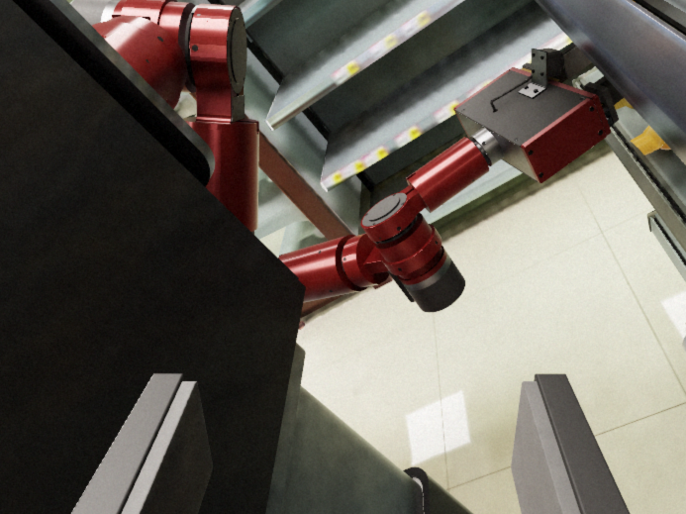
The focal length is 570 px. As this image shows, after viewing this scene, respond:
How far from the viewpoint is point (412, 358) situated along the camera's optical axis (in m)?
1.83

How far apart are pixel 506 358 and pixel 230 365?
52.85 inches

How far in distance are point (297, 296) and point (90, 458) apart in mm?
218

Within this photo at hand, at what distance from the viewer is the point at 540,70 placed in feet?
1.72

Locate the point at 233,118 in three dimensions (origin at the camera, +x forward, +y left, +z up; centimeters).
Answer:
(62.4, 12.0, 15.6)

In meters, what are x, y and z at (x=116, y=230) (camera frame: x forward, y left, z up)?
(0.340, 0.130, 0.017)

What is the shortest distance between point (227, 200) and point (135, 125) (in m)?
0.25

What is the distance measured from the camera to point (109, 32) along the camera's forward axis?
19.89 inches

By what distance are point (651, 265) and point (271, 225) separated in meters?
1.26

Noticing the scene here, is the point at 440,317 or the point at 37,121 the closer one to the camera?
the point at 37,121

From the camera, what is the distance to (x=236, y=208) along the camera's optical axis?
650mm

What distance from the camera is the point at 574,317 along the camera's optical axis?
151.6 cm

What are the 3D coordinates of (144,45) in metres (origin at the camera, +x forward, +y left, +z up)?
(0.515, 0.180, 0.196)

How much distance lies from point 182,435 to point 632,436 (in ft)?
4.37

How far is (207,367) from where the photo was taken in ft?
1.15

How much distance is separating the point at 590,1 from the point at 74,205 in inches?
11.77

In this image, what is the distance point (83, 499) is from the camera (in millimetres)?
103

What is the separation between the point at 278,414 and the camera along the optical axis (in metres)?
0.39

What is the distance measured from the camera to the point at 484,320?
5.679ft
